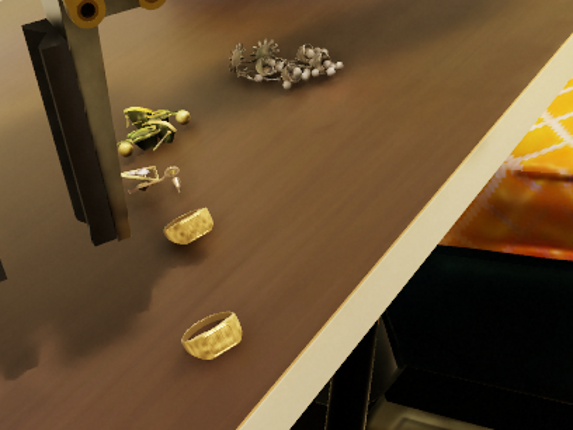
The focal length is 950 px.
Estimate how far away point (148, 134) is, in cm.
45.2
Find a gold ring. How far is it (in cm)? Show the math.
Pixel: (219, 337)
Edges: (186, 349), (239, 323)
Apparent size = √((239 − 186)² + (349 − 323)²) = 59 px
Actual size ≈ 1.9 cm
Distance from the camera = focal length × actual size ÷ apparent size = 950 × 1.9 ÷ 59 = 30.6 cm
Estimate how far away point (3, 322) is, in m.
0.361
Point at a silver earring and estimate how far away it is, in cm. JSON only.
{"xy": [292, 73], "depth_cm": 46.0}
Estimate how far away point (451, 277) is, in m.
1.049
